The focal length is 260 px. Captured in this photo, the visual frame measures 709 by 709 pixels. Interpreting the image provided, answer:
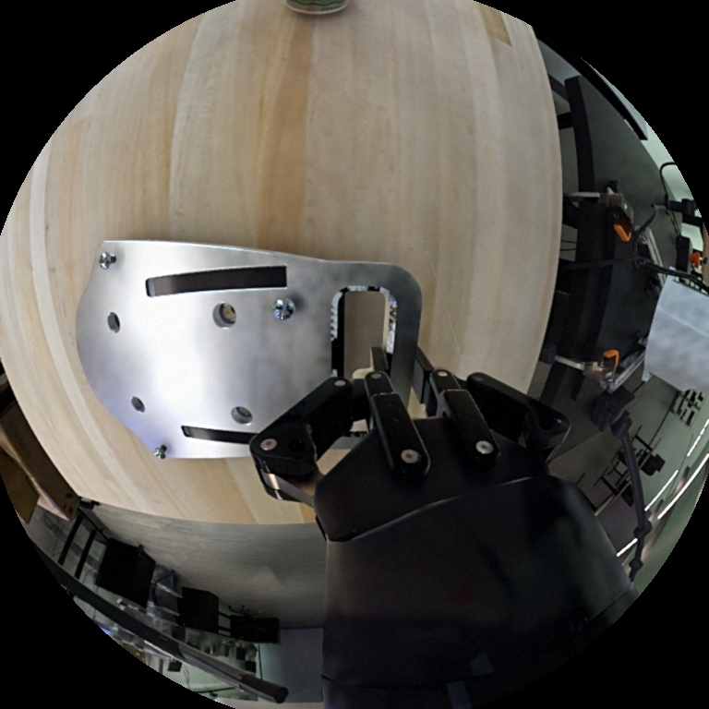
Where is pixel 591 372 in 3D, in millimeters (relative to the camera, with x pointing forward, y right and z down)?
(194, 255, 19)

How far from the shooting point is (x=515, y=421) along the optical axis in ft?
0.362

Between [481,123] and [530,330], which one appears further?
[530,330]

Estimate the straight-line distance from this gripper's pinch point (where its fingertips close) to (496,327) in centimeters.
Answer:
12.5

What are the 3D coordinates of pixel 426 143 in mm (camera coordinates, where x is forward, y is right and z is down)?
(143, 55, -159)

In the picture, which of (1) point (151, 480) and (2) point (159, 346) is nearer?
(2) point (159, 346)

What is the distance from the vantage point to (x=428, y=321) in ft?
0.676

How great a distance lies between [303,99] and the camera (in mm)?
115

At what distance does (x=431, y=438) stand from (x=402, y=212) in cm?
15.4

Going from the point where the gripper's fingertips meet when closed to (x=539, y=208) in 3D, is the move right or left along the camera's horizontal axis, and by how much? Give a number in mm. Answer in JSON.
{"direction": "right", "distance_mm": 153}

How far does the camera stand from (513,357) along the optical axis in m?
0.243

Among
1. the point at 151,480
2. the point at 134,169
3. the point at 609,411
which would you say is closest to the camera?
the point at 134,169

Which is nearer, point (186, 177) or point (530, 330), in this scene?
point (186, 177)

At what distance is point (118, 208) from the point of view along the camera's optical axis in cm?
11.6

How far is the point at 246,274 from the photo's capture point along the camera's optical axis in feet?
0.408

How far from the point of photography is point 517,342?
0.235 m

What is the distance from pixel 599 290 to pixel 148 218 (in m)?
0.459

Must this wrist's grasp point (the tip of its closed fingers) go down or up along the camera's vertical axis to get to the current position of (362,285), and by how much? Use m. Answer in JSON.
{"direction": "up", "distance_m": 0.039}

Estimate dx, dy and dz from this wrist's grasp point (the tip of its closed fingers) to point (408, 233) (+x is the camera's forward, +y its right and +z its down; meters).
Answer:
(0.002, 0.013, -0.093)

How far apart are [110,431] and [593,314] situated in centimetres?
59.0

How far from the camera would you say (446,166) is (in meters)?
0.153

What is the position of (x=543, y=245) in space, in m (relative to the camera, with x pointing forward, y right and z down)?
(0.194, 0.190, -0.110)

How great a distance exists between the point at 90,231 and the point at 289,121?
18.4 cm

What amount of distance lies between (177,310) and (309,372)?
0.091 metres

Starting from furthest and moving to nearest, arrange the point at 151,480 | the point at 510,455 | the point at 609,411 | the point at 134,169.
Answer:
the point at 609,411
the point at 151,480
the point at 134,169
the point at 510,455

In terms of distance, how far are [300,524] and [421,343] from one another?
1.825 metres

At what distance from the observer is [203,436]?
167mm
